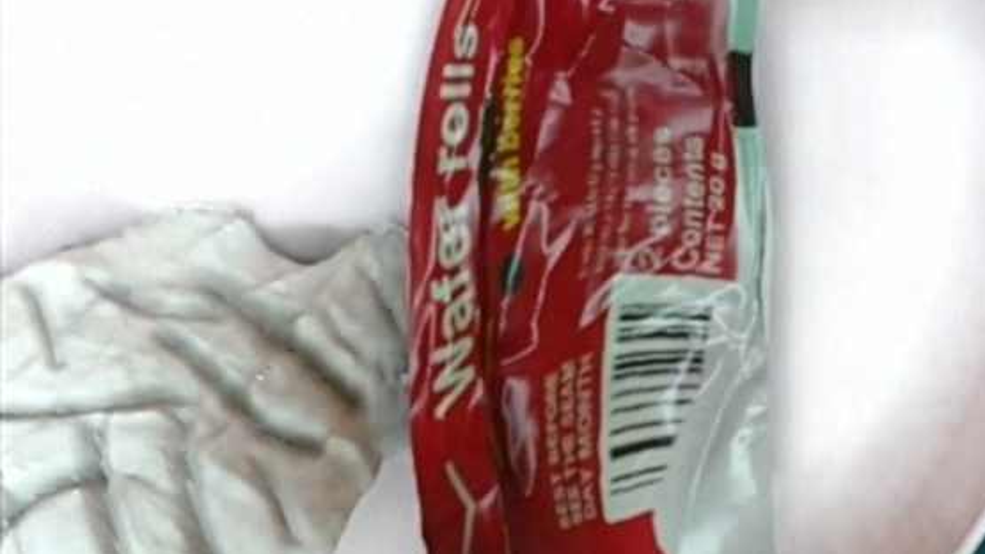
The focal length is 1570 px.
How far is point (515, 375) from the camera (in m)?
0.192
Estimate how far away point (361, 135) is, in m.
0.199
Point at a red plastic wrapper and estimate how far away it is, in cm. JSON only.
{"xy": [515, 308], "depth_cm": 19.1}
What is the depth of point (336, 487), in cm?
18.4
